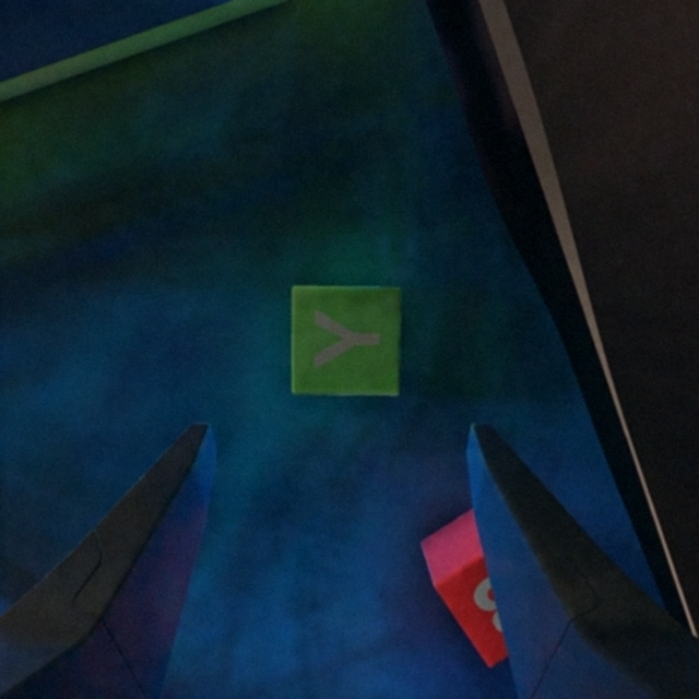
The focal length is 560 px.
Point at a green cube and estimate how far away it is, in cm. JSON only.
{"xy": [346, 356], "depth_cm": 15.2}
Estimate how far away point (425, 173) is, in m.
0.177
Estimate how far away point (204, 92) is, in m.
0.176
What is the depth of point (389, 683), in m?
0.191
